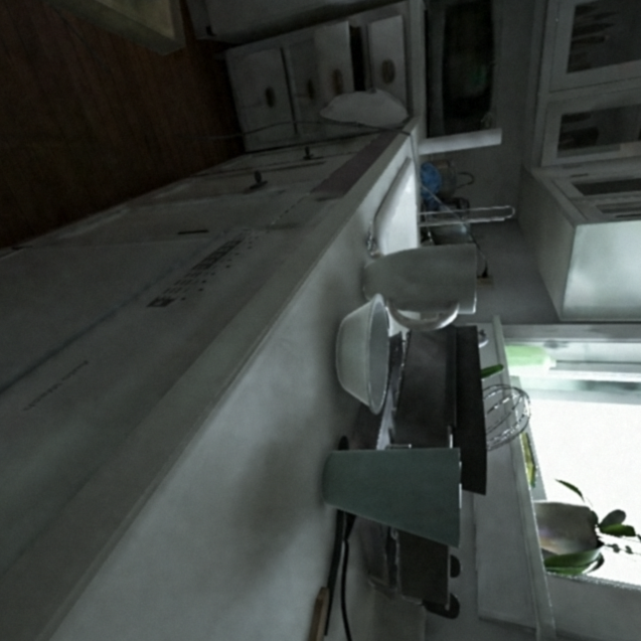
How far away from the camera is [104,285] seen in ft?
1.535

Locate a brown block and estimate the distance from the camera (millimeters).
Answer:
[319,619], 360 millimeters

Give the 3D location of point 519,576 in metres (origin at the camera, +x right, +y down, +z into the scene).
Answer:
(0.352, 0.453, 0.691)

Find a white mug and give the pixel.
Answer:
[397, 285]

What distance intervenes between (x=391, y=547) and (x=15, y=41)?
1.447m

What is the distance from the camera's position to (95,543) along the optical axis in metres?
0.148

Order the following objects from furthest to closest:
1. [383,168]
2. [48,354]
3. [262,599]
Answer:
1. [383,168]
2. [48,354]
3. [262,599]

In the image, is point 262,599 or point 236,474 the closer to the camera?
point 236,474

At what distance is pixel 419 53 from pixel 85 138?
1.258 metres

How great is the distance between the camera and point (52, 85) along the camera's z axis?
3.466 ft

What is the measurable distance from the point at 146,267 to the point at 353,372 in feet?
0.999

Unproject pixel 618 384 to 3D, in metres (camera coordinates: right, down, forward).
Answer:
(0.939, 0.205, 1.252)

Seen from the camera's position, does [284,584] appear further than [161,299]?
No

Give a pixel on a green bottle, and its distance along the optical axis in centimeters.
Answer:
[534,359], 120.2 centimeters

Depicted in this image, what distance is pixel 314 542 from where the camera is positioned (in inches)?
14.58

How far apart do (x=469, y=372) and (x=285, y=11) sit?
1.569 metres

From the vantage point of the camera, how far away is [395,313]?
52.8 centimetres

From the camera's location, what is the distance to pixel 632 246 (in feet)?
3.866

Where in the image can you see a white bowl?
(354, 346)

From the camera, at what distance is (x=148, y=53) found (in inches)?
54.98

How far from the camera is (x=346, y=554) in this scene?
1.445 feet

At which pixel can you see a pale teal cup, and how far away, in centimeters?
(385,483), 35.8 centimeters
